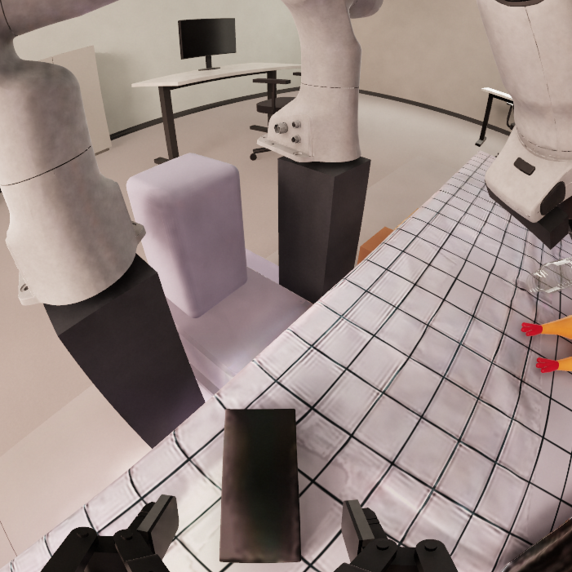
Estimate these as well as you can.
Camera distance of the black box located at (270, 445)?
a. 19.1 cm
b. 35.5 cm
a
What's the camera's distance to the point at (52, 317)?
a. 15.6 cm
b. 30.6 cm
b
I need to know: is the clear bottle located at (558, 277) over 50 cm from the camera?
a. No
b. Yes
a
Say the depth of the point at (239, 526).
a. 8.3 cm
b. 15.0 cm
b
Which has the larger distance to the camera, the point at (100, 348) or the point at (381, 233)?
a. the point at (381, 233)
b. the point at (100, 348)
a
